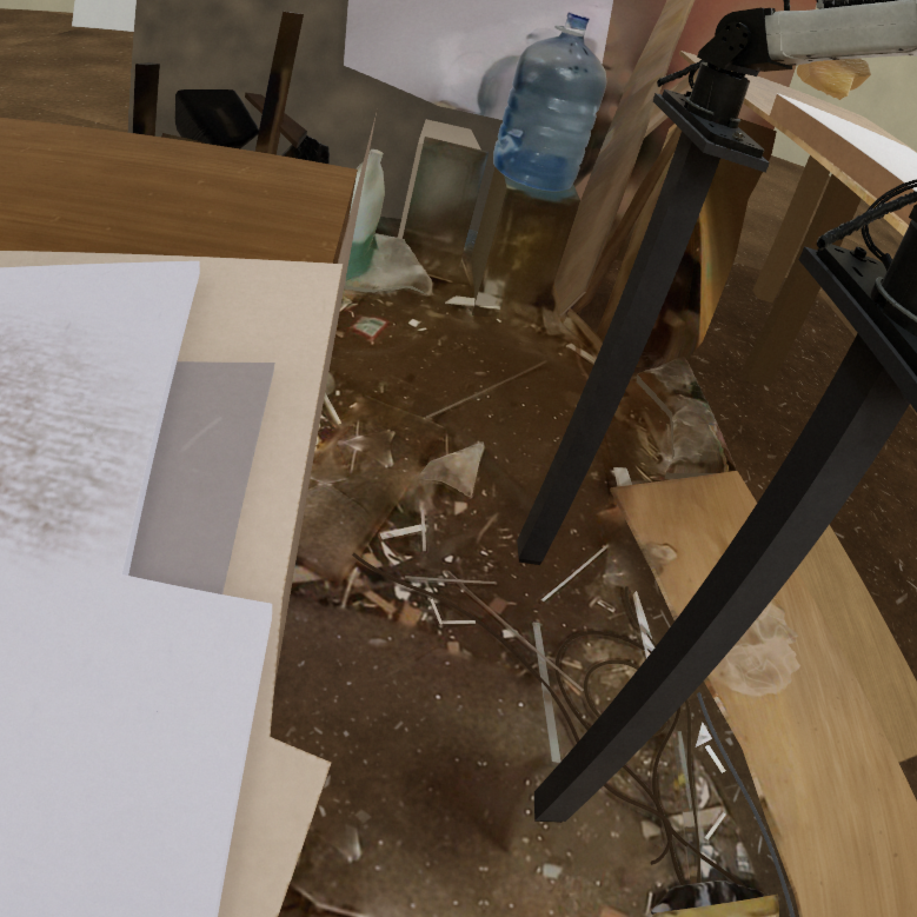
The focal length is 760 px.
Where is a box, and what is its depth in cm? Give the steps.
Location: (439, 211)
Edges: (408, 187), (475, 204)
Size in pixels = sqrt((475 - 408)^2 + (204 - 187)^2) = 69 px
Real size ≈ 18.5 cm
Depth = focal length * real size / size in pixels = 760 * 18.5 / 69 = 203.8 cm
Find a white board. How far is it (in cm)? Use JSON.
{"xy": [868, 165], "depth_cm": 79.0}
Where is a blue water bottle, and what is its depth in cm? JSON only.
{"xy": [549, 104], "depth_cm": 161.0}
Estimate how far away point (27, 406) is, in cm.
17.2
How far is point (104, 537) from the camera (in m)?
0.146
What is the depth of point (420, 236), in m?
1.969
